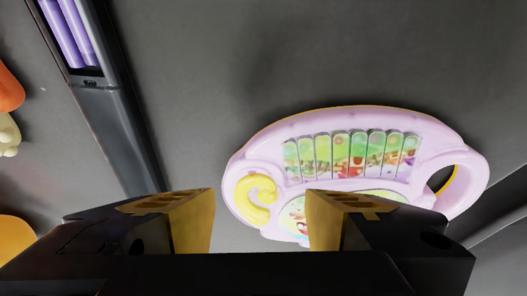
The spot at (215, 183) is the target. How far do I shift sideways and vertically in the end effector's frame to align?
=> 4.6 centimetres left / 3.3 centimetres down
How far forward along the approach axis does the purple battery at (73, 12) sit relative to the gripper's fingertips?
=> About 2.5 centimetres
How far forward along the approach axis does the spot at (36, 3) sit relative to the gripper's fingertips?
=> About 2.6 centimetres
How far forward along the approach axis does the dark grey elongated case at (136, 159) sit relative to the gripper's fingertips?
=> About 6.4 centimetres
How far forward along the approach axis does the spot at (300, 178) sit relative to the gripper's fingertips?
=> About 5.0 centimetres
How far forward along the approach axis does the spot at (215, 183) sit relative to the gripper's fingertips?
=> About 9.2 centimetres
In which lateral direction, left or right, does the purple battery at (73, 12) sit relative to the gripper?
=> Left
